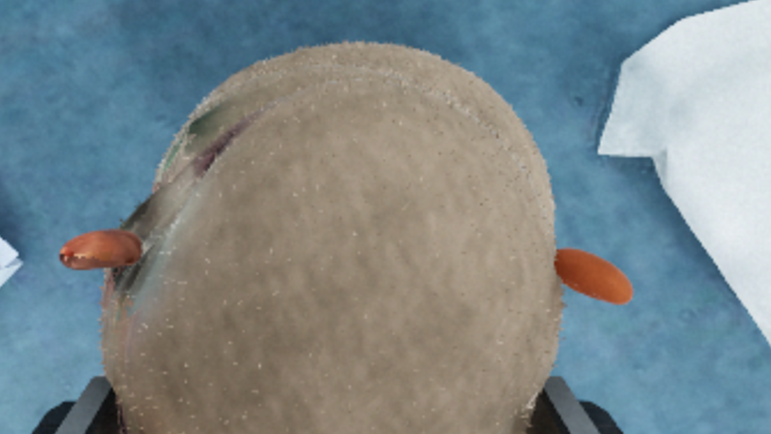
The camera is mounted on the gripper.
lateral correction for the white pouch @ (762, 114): right
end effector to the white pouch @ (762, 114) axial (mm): 194
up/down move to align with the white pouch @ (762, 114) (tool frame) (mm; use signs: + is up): 45
